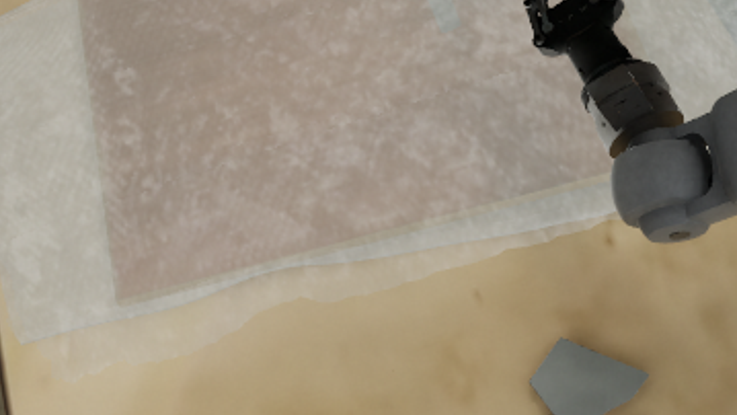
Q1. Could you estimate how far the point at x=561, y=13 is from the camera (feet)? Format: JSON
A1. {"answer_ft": 4.3}

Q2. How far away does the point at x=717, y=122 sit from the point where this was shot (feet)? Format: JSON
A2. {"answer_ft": 3.9}

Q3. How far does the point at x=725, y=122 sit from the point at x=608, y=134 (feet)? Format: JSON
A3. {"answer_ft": 0.4}

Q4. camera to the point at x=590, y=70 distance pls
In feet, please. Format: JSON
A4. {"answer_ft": 4.2}

